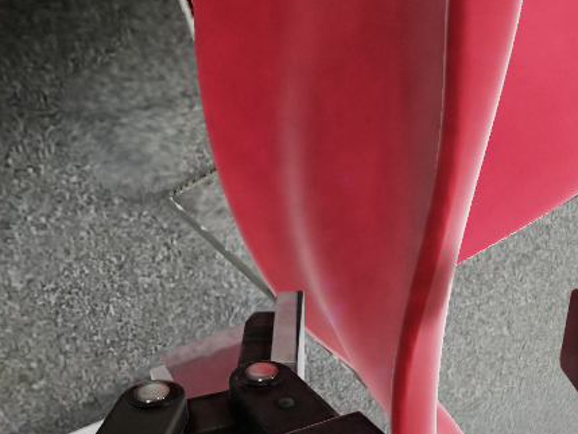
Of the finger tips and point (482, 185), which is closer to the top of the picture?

Point (482, 185)

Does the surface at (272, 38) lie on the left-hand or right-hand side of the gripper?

Left

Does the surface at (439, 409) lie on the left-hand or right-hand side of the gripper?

Right

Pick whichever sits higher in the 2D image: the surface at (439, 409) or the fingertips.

The fingertips

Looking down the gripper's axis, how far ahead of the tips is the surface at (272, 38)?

About 18.5 centimetres

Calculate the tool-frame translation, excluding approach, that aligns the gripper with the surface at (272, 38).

Left: 4.9 centimetres; up: 5.9 centimetres

